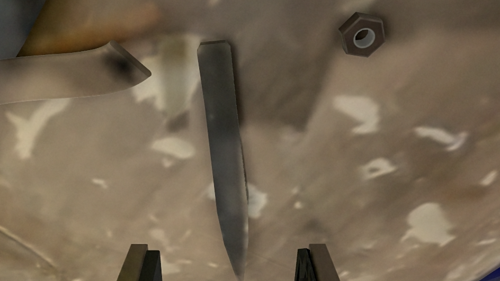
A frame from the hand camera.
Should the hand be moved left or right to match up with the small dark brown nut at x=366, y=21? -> For the small dark brown nut at x=366, y=21, it's right.
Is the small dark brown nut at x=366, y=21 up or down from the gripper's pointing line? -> In the gripper's own frame, pointing straight at the small dark brown nut at x=366, y=21 requires the gripper to move up.
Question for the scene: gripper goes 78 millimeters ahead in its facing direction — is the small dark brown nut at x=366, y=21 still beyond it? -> No.
